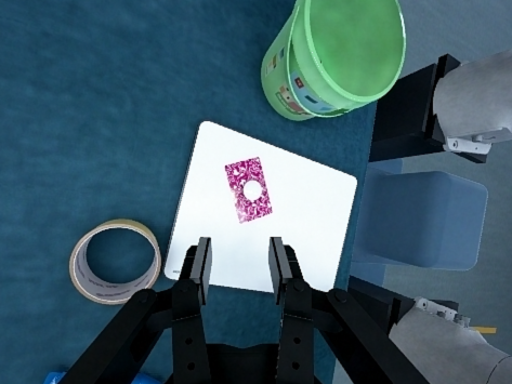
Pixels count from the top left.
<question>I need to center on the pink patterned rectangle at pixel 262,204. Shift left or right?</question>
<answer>Right, as far as I can tell.</answer>
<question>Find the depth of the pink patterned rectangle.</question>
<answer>354 mm or so.</answer>
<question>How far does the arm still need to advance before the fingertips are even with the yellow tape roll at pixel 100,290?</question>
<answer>Something like 59 mm.</answer>
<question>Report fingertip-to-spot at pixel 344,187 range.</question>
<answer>It's 323 mm.</answer>
